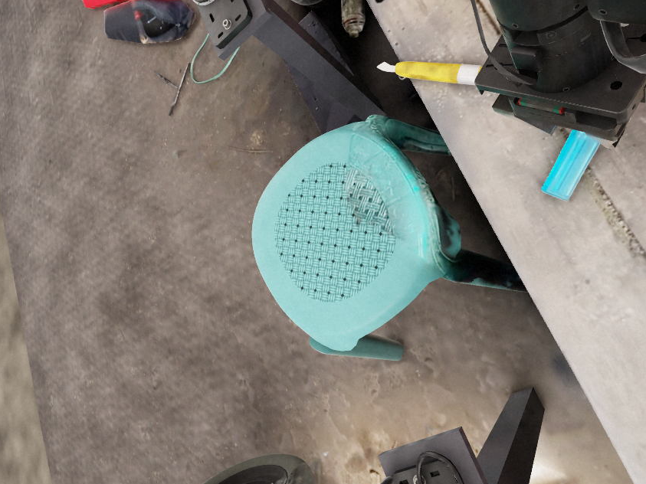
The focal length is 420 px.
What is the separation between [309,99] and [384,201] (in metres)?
0.66

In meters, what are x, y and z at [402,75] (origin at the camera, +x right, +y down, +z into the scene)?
(0.086, -0.179, 0.452)

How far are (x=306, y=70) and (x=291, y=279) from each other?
0.42 m

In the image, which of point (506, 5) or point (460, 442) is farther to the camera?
point (460, 442)

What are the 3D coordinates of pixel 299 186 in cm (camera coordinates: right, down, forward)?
(-3.8, -9.2, 70.3)

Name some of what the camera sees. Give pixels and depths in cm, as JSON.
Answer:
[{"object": "blue lighter", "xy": [580, 155], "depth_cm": 35.4}, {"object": "yellow handled scraping knife", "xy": [434, 70], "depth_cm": 43.0}, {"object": "green plastic stool", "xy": [350, 245], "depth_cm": 64.6}, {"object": "dark pouch", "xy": [172, 13], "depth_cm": 159.4}]

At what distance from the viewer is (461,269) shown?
1.986ft

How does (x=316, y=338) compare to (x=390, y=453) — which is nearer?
(x=390, y=453)

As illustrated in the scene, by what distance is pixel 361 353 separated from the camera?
2.721ft

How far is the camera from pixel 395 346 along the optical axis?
1.00 metres

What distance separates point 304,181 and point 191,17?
1.23 m

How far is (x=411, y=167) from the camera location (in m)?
0.61

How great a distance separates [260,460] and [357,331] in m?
0.80

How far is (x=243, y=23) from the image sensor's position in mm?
579

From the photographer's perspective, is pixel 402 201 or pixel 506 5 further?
pixel 402 201

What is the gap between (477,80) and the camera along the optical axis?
0.966ft

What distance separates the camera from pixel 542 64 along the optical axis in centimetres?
23.4

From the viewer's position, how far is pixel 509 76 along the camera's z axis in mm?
240
